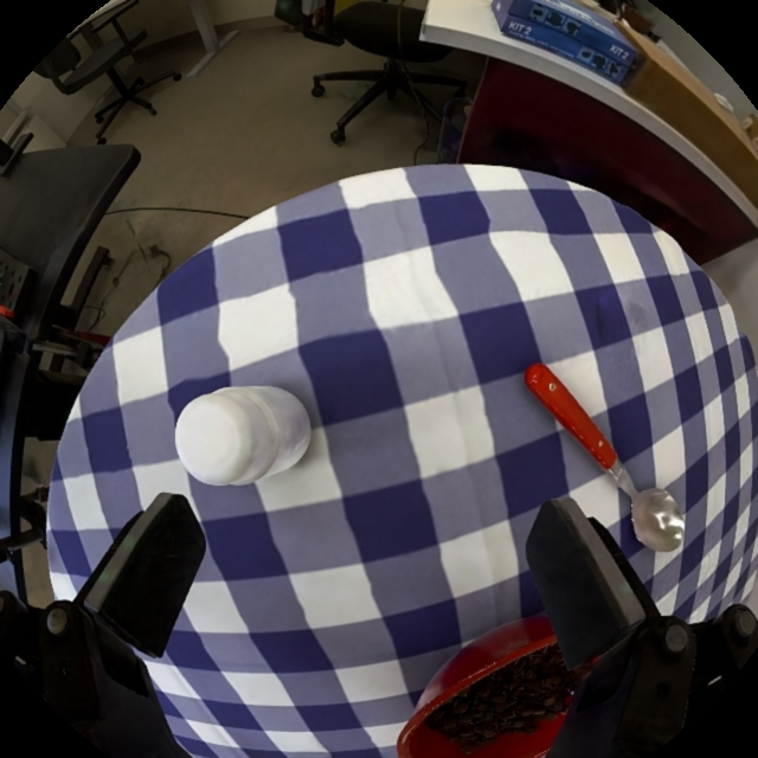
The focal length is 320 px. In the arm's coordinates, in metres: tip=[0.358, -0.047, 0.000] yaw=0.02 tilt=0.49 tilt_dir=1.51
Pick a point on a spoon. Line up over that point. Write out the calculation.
Spoon: at (655, 511)
Spot straight below the gripper: (364, 453)
Offset right in the image: about 0.213 m
Offset up in the image: about -0.060 m
Image right, in the arm's axes = (cos(yaw), sin(yaw)) = (cos(0.02), sin(0.02)) = (1.000, 0.020)
Image up, in the arm's axes = (-sin(yaw), cos(yaw)) = (-0.020, 1.000)
Move = offset right * image right + offset up * image up = 0.213 * (1.000, 0.020) + (-0.060) * (-0.020, 1.000) = (0.214, -0.056) m
New position = tip + move = (0.358, -0.047) + (0.214, -0.056) = (0.572, -0.103) m
Length of the move = sqrt(0.214^2 + (-0.056)^2) = 0.221 m
Lined up before the move (within 0.02 m)? 0.221 >= 0.02, so no
